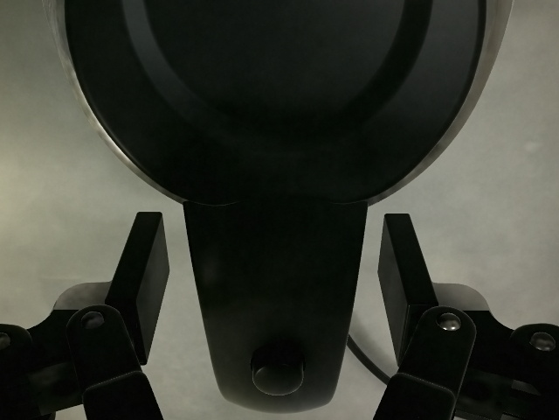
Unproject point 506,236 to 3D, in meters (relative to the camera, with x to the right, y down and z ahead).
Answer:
(0.159, 0.019, 0.404)

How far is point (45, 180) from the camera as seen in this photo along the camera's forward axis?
0.379 meters

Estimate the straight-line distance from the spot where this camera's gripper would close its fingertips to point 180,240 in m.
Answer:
0.243

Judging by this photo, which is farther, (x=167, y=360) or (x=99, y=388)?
(x=167, y=360)

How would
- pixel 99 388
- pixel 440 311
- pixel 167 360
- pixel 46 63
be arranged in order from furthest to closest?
pixel 167 360, pixel 46 63, pixel 440 311, pixel 99 388

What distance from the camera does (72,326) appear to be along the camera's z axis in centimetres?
12.2

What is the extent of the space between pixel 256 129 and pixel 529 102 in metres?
0.285

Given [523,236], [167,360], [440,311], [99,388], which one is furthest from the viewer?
[167,360]

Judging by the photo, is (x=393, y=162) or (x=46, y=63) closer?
(x=393, y=162)

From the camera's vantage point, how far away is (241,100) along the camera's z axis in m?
0.114

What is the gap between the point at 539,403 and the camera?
119 mm

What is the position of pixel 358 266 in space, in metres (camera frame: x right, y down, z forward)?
(0.019, 0.013, 0.135)

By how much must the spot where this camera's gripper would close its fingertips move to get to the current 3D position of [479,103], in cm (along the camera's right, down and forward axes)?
(12.3, -7.2, 17.7)

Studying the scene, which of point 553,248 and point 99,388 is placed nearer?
point 99,388

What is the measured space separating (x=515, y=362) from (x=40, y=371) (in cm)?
9.8

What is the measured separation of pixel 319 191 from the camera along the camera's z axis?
0.121m

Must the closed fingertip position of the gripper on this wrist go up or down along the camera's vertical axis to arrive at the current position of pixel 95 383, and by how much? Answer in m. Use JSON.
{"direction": "down", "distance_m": 0.025}

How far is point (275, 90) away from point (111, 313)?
5.9 cm

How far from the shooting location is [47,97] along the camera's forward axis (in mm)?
348

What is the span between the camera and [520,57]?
13.14 inches

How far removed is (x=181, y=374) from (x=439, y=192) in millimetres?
260

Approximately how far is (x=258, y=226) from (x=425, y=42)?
5.1 centimetres

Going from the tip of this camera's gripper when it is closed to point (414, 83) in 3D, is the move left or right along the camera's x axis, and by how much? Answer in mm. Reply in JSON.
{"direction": "right", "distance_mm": 28}

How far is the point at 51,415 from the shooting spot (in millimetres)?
130

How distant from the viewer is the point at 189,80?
113mm

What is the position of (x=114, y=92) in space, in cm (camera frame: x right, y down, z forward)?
(-3.2, -2.3, 11.3)

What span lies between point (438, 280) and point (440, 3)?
1.131 ft
